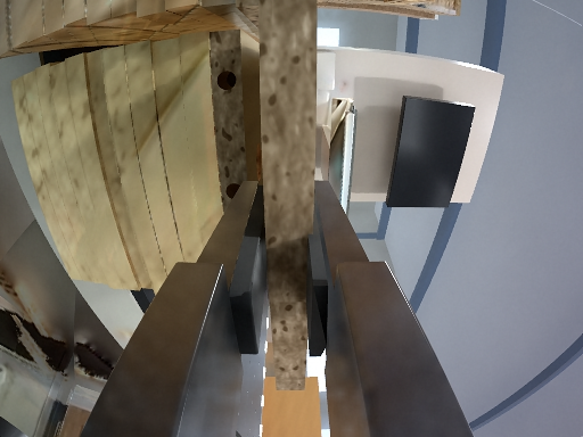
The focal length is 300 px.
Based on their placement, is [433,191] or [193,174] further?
[433,191]

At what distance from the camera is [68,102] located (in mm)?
73

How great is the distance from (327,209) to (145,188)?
59 mm

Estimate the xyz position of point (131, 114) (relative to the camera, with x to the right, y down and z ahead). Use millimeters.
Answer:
(-46, -30, 74)

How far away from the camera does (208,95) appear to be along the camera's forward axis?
0.073 metres

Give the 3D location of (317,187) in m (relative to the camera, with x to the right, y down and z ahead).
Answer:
(0.006, -0.008, 0.073)

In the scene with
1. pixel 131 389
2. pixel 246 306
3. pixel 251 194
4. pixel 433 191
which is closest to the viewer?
pixel 131 389

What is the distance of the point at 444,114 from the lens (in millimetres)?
1018

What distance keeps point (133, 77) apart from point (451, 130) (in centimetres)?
124.8

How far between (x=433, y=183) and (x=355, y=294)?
1342 mm

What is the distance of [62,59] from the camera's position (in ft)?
0.307

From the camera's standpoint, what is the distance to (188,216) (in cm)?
9.1

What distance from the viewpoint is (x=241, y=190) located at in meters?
0.071

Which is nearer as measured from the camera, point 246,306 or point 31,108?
point 246,306

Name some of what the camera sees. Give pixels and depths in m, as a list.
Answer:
- wood board (285,113): 0.042 m

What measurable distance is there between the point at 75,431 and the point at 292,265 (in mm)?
1324

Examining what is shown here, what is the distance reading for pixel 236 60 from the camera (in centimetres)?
6.9

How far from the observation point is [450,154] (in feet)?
3.677
